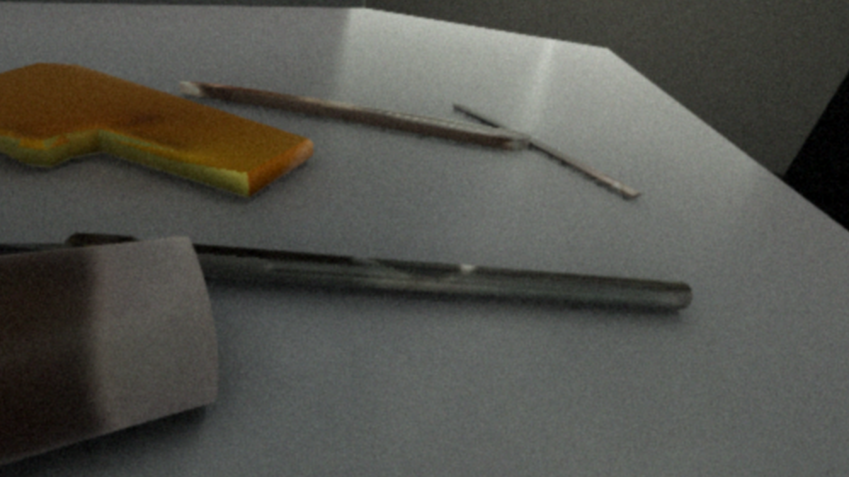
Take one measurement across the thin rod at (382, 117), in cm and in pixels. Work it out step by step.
Physical size ≈ 16.3 cm
Opposite edges: (180, 82), (528, 143)
Size in pixels = √((528 − 180)² + (143 − 82)²) = 353 px
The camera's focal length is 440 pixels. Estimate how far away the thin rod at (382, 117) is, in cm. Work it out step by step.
Distance = focal length × physical size ÷ size in pixels = 440 × 16.3 ÷ 353 = 20.3 cm
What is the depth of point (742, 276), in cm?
12.3
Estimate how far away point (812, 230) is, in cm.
16.2
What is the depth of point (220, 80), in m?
0.241
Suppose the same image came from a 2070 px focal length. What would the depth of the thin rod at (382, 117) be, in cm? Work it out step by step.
Distance = focal length × physical size ÷ size in pixels = 2070 × 16.3 ÷ 353 = 95.6 cm
